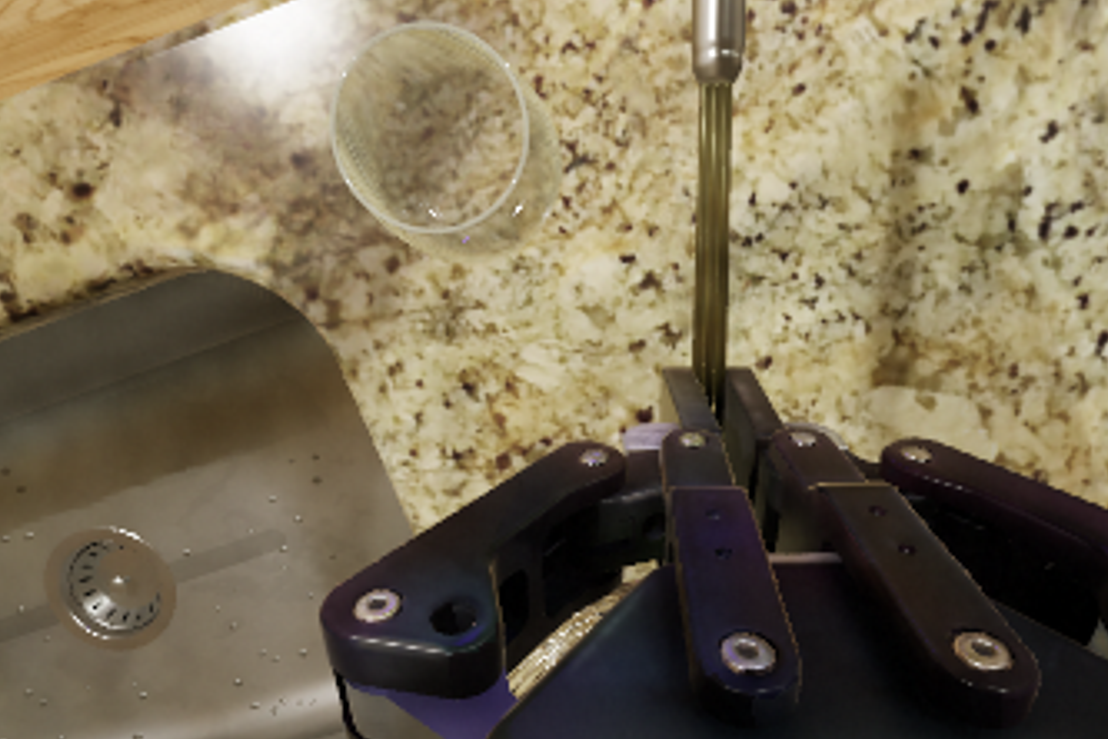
Is the clear drinking glass at x=424, y=131 small enough across to fit a 0.041 m opening? True or false?
Answer:
false
